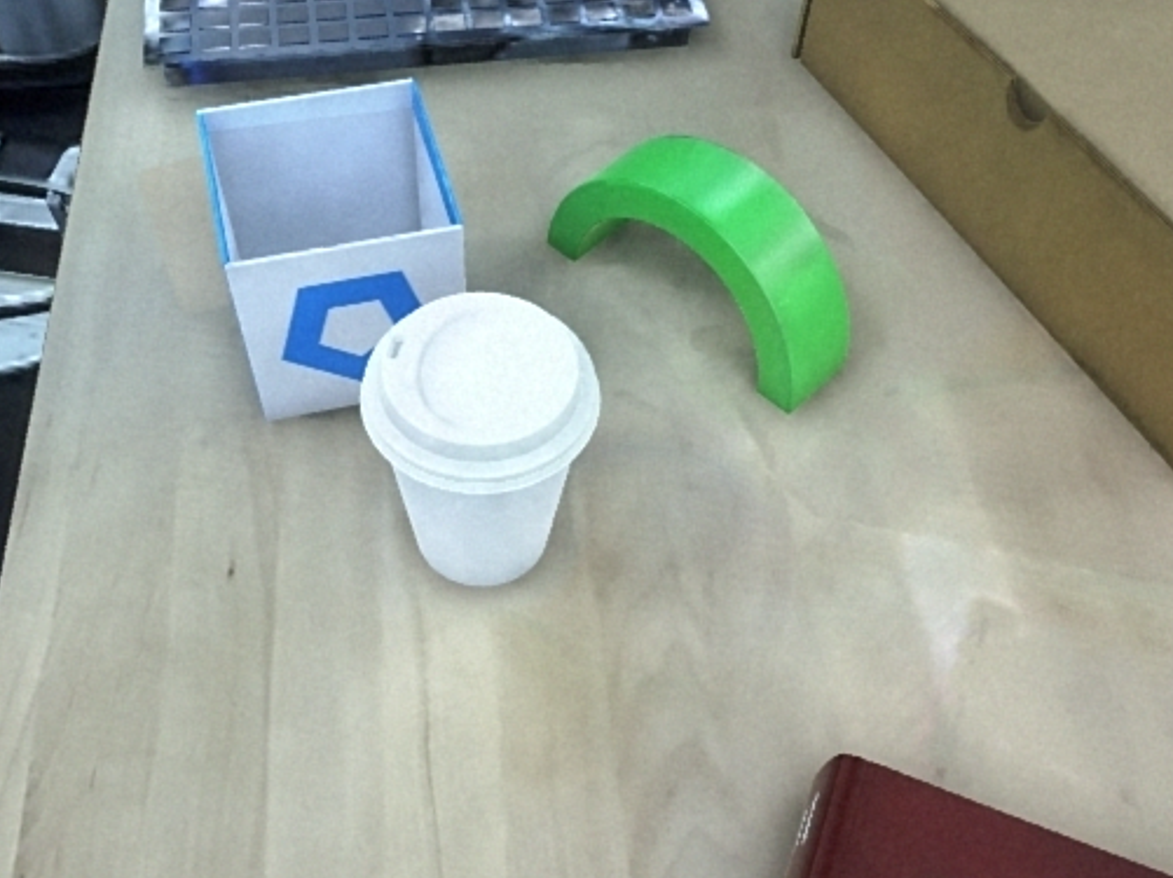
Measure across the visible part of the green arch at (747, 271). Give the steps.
Actual span: about 13.1 cm
Endpoints: (601, 168), (847, 342)
Span in pixels = sqrt((847 - 601)^2 + (342 - 168)^2) = 301 px
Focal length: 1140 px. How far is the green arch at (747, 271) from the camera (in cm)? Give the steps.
Distance = focal length * actual span / span in pixels = 1140 * 13.1 / 301 = 49.6 cm
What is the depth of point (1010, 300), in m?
0.542
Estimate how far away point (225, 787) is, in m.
0.411
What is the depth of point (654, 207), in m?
0.483
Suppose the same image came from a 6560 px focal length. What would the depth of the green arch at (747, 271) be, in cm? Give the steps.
Distance = focal length * actual span / span in pixels = 6560 * 13.1 / 301 = 285.5 cm
